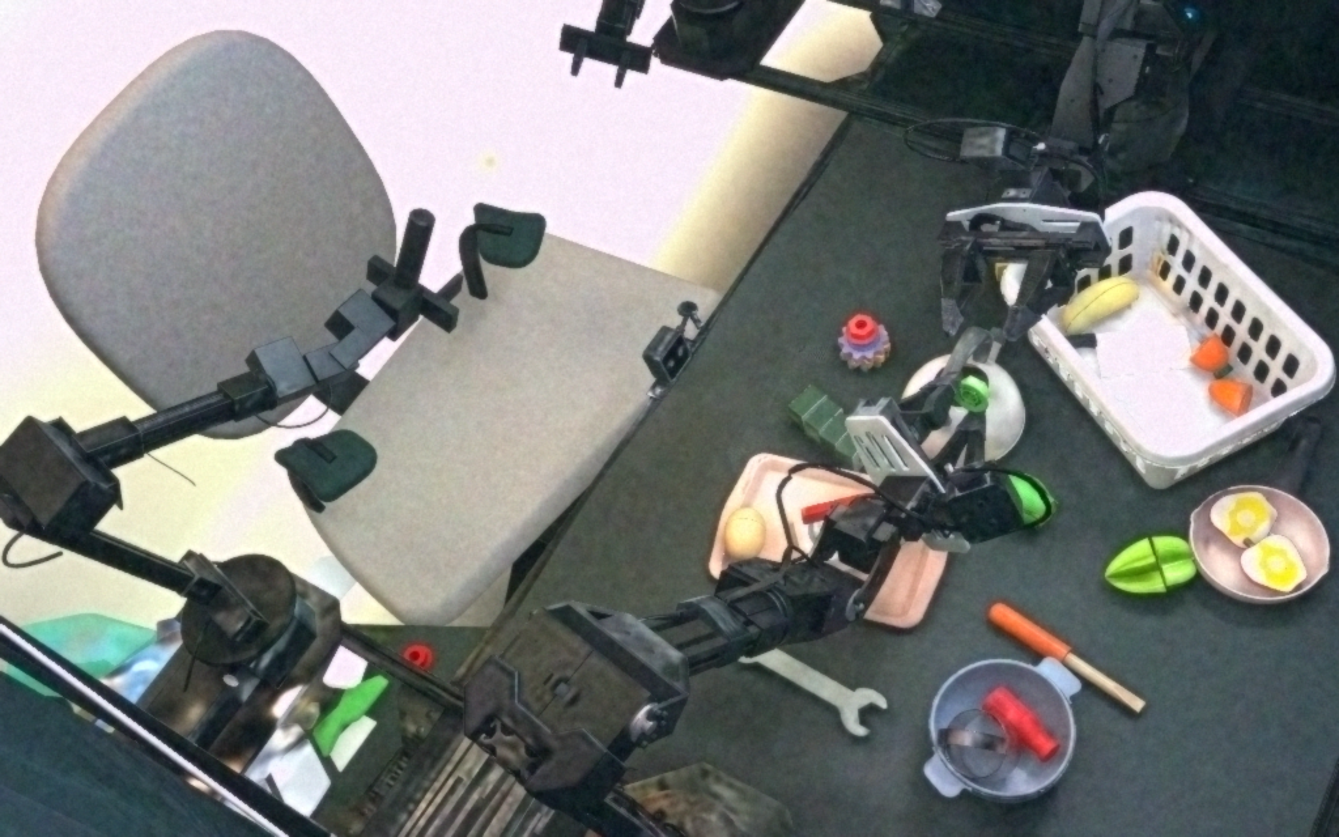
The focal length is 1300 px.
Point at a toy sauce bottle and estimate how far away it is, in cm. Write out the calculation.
Position in the image: (1028, 731)
Opposite edges: (990, 695), (1055, 753)
Size in pixels = √((1055 − 990)² + (753 − 695)²) = 87 px
Actual size ≈ 7.1 cm
Depth = focal length × actual size / size in pixels = 1300 × 7.1 / 87 = 106.1 cm
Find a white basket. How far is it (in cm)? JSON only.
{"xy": [1155, 413], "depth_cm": 128.9}
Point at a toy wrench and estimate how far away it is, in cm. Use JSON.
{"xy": [834, 691], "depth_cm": 119.7}
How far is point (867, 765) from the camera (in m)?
1.17
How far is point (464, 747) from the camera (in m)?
1.25
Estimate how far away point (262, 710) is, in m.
1.28
